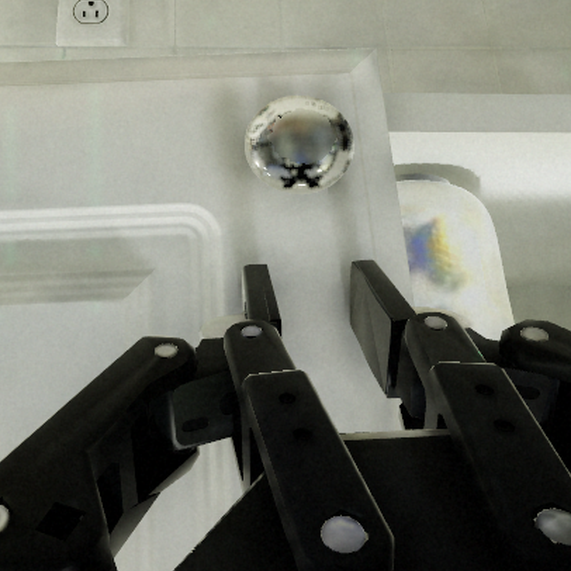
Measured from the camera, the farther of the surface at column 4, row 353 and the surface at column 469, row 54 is the surface at column 469, row 54.
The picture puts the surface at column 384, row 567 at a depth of 71mm.
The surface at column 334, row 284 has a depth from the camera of 180mm.
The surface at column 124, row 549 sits 158mm from the camera.
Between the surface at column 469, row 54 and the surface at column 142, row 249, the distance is 535mm.
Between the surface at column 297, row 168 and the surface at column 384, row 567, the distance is 108mm.
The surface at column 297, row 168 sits 158mm from the camera.
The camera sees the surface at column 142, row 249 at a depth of 179mm.
